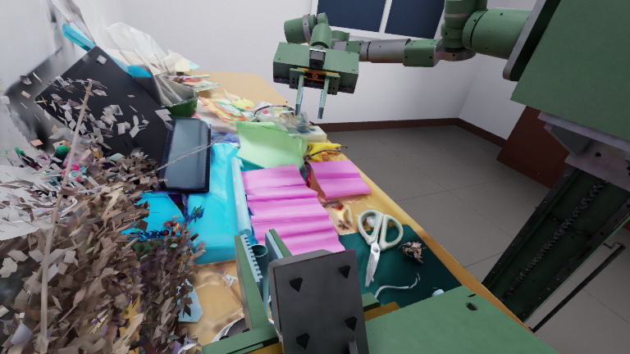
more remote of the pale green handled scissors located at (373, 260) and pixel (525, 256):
Pixel (525, 256)
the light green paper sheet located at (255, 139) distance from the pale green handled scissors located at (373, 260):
15.5 inches
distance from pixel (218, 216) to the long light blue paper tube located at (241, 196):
2.1 inches
